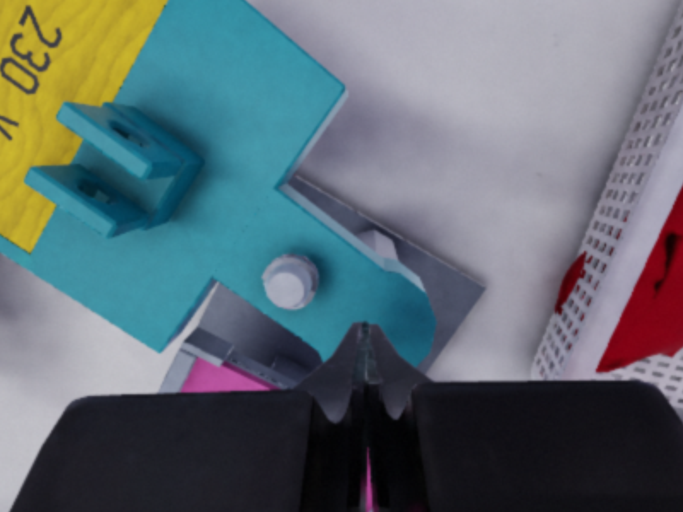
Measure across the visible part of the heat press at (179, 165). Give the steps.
Actual span ~ 13.4 cm
Edge pixels: (69, 296), (289, 37)
Apparent span = sqrt((289 - 69)**2 + (296 - 37)**2) = 340 px
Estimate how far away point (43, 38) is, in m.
0.145
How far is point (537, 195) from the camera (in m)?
0.295
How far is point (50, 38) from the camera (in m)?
0.145
